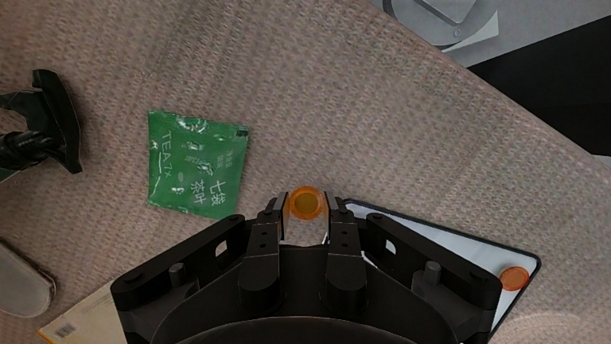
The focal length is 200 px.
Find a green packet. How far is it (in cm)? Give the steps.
Pixel: (184, 184)
Endpoints: (182, 212), (198, 118)
Size in the image = sqrt((198 - 182)**2 + (212 - 118)**2) = 95 px
Physical size ~ 9.8 cm
Depth = focal length * physical size / size in the image = 200 * 9.8 / 95 = 20.6 cm
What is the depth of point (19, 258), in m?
0.216
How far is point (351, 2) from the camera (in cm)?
16.0
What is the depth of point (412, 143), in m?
0.186
